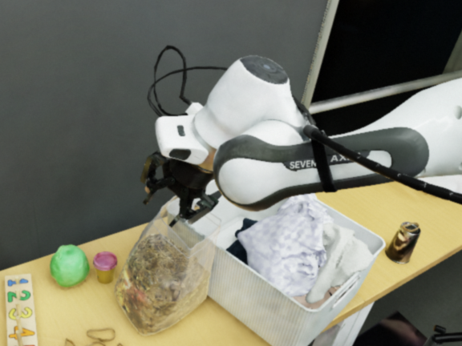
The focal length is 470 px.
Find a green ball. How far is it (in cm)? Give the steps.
Position in the image: (77, 270)
Edge pixels: (55, 252), (83, 280)
Apparent span = √((83 - 55)² + (280 - 252)²) = 40 px
Real span ≈ 8.0 cm
Distance = focal length · real span / apparent span = 470 · 8.0 / 40 = 94.0 cm
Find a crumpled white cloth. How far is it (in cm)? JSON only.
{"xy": [346, 262], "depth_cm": 90.4}
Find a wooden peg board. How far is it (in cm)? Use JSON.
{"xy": [22, 315], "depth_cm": 89.0}
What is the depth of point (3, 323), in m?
0.885
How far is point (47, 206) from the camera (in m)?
1.005
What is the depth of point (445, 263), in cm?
238.5
